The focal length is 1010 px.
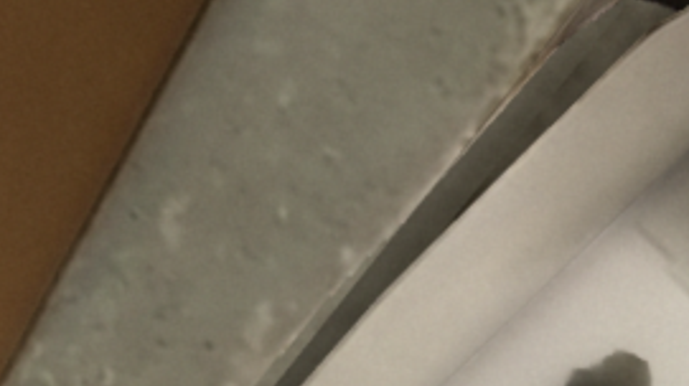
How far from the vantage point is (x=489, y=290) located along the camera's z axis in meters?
0.182

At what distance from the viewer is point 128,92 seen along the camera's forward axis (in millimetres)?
199

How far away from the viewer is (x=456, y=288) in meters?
0.174

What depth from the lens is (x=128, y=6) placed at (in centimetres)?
18.5

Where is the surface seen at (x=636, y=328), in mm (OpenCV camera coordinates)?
(56, 26, 188)

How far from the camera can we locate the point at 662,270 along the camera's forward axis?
187 millimetres

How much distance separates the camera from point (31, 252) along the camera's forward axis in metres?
0.203

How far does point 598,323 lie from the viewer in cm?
19.2

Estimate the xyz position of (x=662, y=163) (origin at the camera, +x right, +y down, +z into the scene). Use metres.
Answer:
(0.059, -0.005, 0.185)

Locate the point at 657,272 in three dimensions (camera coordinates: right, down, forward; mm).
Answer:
(59, 15, 188)

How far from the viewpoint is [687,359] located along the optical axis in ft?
0.604

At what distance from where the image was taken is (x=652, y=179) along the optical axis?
0.187 metres
